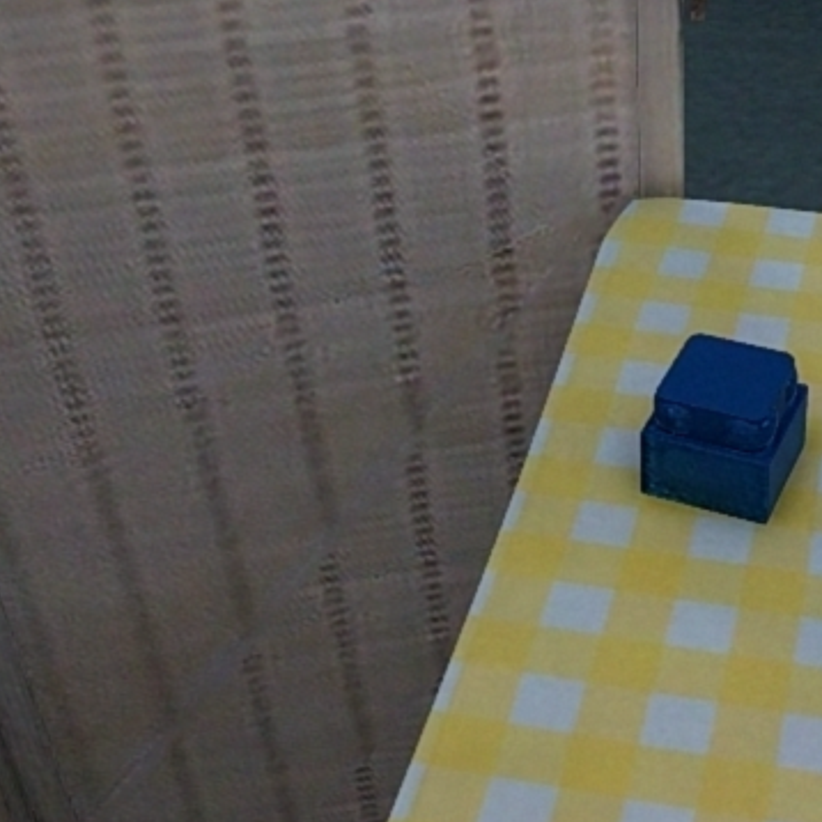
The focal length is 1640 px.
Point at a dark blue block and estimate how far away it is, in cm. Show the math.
Pixel: (735, 430)
Opposite edges: (705, 509), (746, 344)
Size in the image = √((746 - 705)² + (509 - 344)²) = 170 px
Actual size ≈ 8.1 cm
Distance = focal length · actual size / size in the image = 1640 · 8.1 / 170 = 78.1 cm
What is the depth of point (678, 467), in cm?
77.1
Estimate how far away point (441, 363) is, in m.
1.06
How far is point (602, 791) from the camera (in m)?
0.65
